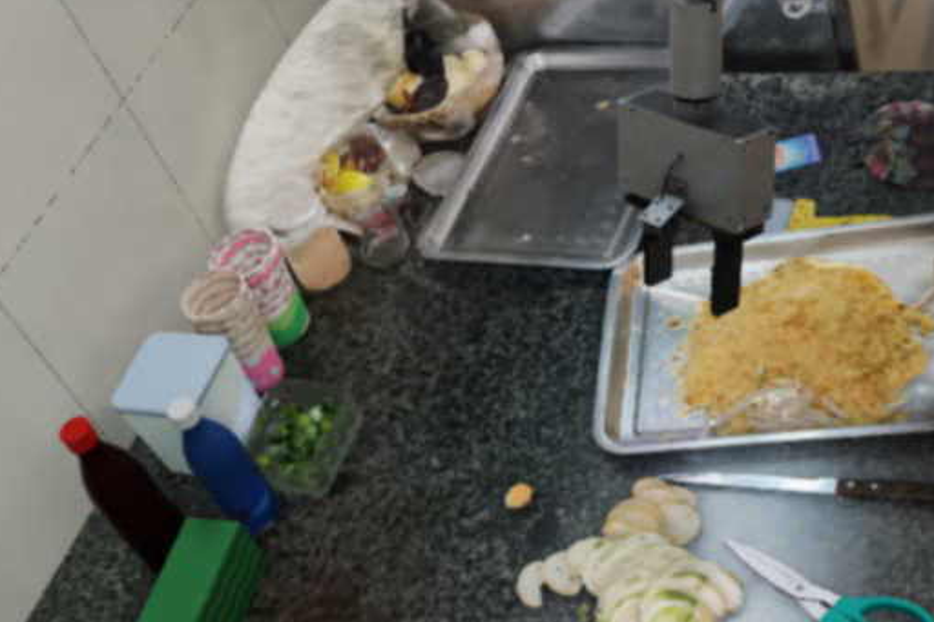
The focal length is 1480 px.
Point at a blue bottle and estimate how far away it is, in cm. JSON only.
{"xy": [216, 456], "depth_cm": 153.5}
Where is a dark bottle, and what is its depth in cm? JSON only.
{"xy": [137, 493], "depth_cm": 152.8}
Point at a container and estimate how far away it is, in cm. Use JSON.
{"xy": [176, 371], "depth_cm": 163.9}
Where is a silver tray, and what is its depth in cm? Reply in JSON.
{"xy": [650, 385], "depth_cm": 157.1}
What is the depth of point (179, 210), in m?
1.83
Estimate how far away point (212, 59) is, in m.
1.85
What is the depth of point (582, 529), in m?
1.48
